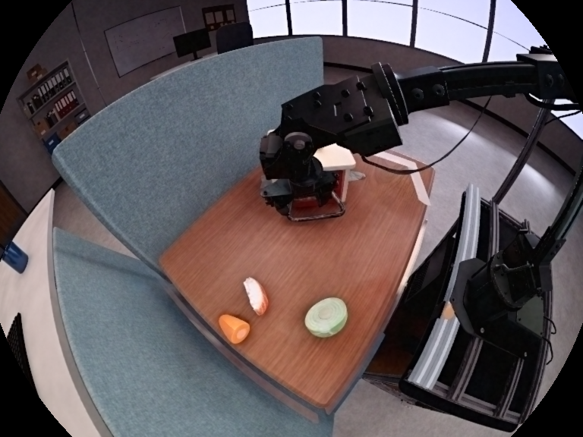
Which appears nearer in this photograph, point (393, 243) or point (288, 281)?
point (288, 281)

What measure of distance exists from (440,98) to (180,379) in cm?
39.7

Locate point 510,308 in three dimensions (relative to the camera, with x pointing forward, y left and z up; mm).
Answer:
(169, -314, -129)

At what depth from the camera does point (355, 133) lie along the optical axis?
0.11 metres

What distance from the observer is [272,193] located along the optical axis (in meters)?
0.25

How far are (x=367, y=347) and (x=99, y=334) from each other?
1.211 feet

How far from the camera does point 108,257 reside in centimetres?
35.5

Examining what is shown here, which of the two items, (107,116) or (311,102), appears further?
(107,116)

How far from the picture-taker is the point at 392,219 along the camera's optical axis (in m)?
0.38

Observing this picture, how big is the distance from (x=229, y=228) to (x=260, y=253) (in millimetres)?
87

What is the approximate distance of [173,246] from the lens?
380 millimetres

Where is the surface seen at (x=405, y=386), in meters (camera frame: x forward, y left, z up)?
(0.220, -0.174, -0.255)

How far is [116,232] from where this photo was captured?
0.915ft

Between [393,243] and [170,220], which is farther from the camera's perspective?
[170,220]

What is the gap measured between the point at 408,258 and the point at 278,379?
0.926 ft

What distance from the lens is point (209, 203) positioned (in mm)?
449

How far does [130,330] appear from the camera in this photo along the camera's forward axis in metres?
0.23
